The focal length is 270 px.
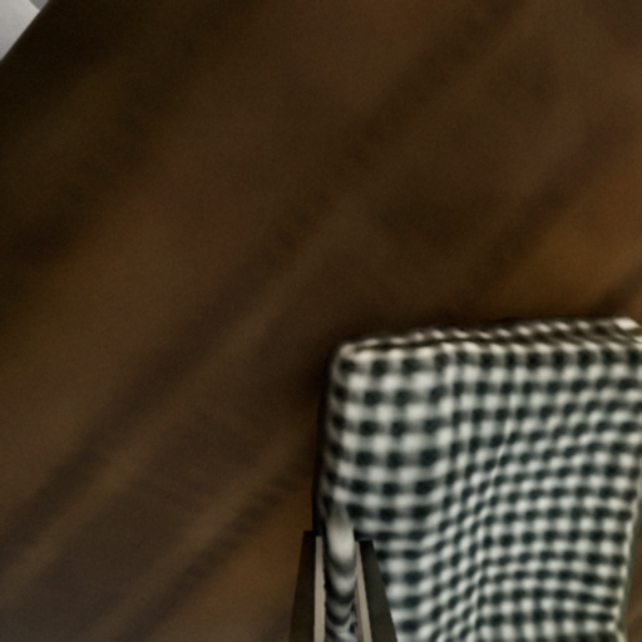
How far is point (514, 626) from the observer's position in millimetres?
118

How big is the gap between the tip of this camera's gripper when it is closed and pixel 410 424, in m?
0.056

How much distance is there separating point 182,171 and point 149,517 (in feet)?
0.428

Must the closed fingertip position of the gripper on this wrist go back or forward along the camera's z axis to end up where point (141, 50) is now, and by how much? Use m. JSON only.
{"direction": "back", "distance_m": 0.017}

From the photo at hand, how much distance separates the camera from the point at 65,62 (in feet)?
0.255

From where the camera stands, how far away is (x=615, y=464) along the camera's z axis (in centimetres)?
10.7

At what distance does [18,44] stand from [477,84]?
0.139 meters

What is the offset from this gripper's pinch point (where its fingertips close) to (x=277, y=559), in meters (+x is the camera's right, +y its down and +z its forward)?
(-0.025, 0.025, 0.025)

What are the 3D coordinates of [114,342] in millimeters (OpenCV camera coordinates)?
(-71, 8, 94)

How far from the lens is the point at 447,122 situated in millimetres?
95

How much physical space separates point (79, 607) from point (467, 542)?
0.160m

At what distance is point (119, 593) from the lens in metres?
0.115

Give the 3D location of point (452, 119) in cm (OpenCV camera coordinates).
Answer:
(4.5, -7.0, 9.5)

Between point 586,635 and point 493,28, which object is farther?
point 586,635

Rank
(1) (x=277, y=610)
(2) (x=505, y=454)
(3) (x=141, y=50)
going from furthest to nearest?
(1) (x=277, y=610) → (2) (x=505, y=454) → (3) (x=141, y=50)

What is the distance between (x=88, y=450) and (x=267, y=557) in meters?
0.087

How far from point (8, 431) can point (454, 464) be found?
155 mm

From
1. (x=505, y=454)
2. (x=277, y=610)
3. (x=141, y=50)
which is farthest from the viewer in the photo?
(x=277, y=610)

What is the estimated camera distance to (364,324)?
0.346 feet

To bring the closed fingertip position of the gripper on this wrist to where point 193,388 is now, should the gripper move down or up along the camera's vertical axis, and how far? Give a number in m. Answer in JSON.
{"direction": "up", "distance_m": 0.057}

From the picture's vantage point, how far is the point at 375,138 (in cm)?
9.3

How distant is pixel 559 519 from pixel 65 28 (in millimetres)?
237

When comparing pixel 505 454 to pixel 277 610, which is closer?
pixel 505 454

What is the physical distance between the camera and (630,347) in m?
0.096

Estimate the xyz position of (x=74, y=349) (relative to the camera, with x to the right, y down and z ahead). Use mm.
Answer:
(-84, 10, 93)

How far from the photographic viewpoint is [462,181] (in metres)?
0.100

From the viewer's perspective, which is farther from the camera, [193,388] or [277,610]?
[277,610]
